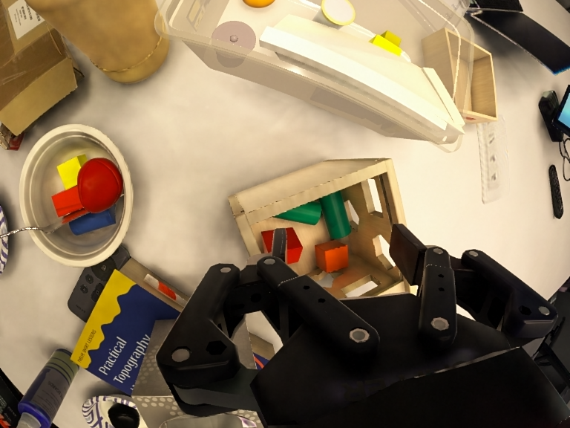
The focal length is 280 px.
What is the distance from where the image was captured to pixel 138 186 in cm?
30.3

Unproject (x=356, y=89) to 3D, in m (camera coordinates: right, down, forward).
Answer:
(0.072, -0.124, 0.251)

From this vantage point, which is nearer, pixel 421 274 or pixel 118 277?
pixel 421 274

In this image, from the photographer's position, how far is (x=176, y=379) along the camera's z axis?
0.207 feet

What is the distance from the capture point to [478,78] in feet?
1.215

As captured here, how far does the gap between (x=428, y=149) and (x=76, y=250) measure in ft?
1.681

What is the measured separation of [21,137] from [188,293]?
32.4cm

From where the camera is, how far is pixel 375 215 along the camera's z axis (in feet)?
0.885

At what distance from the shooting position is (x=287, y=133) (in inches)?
13.28

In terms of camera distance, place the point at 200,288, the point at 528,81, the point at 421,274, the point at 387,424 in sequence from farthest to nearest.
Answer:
the point at 528,81, the point at 421,274, the point at 200,288, the point at 387,424

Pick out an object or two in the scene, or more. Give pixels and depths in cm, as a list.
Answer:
- black panel (531, 36): 32.7 cm
- red toy (99, 185): 22.7 cm
- purple spray bottle (56, 373): 24.9 cm
- orange block (332, 253): 32.5 cm

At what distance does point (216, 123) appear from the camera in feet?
1.031

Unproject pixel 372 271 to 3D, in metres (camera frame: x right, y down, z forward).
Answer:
(0.103, 0.067, 0.307)

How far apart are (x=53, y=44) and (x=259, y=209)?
1.039 ft

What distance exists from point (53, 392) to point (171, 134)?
0.386 m

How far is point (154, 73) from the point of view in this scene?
281 mm

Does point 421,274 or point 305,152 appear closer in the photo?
point 421,274

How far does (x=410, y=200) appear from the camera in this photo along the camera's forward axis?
1.312 ft
